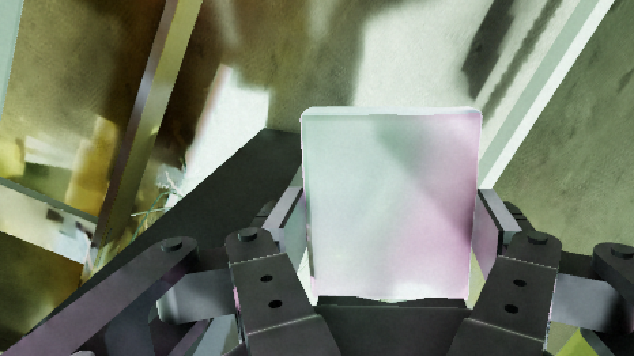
Say the depth of the block at <363, 207>.
143 millimeters
Depth estimate for the surface at <260, 12>, please.
989 millimeters
How much distance lies between the block at <363, 207> and the surface at <441, 76>, point to point?
919 millimeters
Camera-to-surface at <568, 143> range?
980 millimeters
Depth reading at the surface at <577, 109>?
948 millimeters
How much distance separates the camera from the surface at <18, 321>?
1428 millimeters
What distance separates the surface at <78, 265> from the camera?
1323 millimeters
